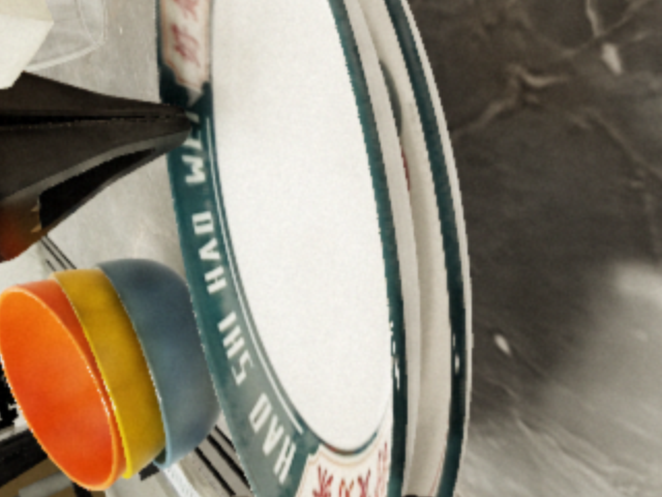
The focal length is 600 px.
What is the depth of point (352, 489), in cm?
14.7
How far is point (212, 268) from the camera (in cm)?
24.9
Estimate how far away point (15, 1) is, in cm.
12.5
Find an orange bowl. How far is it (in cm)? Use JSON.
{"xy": [61, 413], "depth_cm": 34.4}
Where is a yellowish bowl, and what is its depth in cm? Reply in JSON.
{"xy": [121, 386], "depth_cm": 27.1}
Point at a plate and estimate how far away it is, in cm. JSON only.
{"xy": [340, 450], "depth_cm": 16.3}
